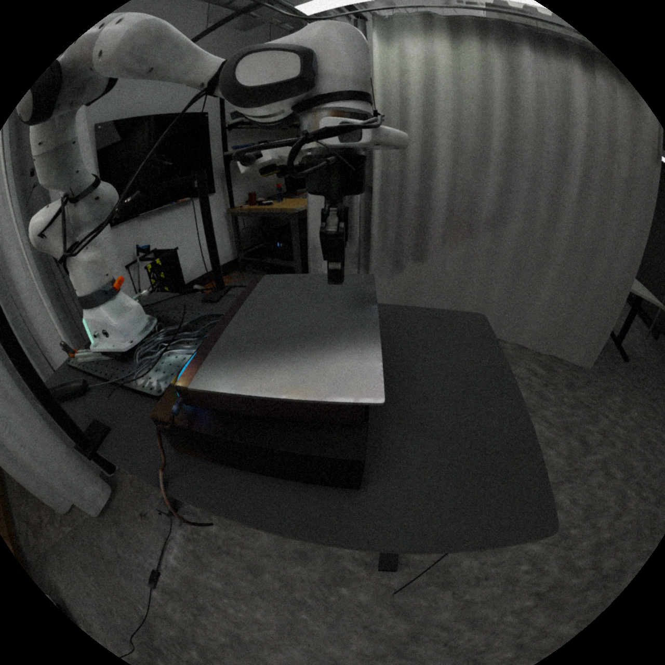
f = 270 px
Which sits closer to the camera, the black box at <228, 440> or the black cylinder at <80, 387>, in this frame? the black box
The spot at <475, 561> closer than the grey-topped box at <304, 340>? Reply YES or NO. NO
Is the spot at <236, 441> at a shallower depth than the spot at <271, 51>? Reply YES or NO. NO
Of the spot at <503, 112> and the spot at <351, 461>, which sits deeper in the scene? the spot at <503, 112>
